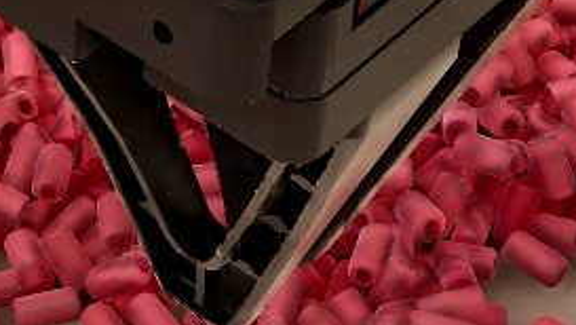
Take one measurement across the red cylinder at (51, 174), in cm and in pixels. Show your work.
Real size ~ 1.0 cm
Edge pixels: (46, 202), (58, 143)
Apparent size = sqrt((58 - 46)**2 + (202 - 143)**2) = 60 px
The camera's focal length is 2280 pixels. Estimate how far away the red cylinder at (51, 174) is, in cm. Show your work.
Depth = focal length * real size / apparent size = 2280 * 1.0 / 60 = 38.0 cm
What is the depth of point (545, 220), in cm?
37.5
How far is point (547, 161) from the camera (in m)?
0.373
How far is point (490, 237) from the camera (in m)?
0.383
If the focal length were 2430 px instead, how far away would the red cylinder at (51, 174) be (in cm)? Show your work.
Depth = focal length * real size / apparent size = 2430 * 1.0 / 60 = 40.5 cm
